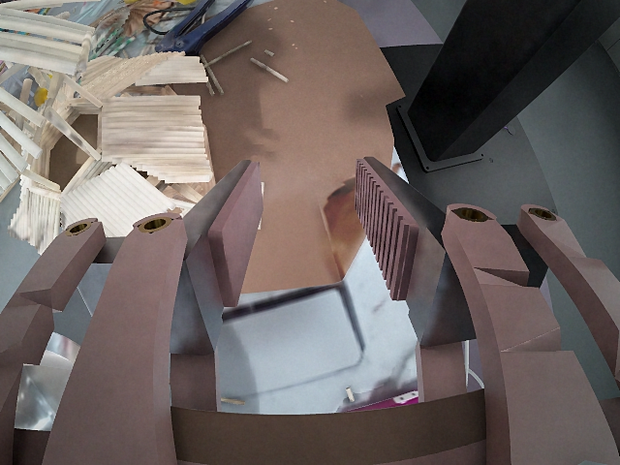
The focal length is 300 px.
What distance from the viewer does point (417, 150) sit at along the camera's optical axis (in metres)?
0.590

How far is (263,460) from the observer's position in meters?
0.018

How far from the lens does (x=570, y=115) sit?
1.027 meters

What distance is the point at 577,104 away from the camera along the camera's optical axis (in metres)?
1.048

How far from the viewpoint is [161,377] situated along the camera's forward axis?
21 mm

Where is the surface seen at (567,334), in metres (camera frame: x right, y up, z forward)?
(1.054, -0.419, 0.835)

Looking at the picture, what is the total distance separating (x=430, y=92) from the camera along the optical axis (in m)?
0.485

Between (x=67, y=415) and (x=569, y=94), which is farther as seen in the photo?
(x=569, y=94)

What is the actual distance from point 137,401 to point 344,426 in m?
0.016

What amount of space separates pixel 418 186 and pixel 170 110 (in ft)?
1.688

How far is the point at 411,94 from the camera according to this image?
631 millimetres

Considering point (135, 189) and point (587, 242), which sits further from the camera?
point (587, 242)

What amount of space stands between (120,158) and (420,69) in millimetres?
736

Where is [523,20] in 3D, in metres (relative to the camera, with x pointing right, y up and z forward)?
(0.250, 0.248, 0.218)

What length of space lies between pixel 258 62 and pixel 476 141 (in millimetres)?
450

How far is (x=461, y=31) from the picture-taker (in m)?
0.331

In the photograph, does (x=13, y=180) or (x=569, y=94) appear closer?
(x=13, y=180)
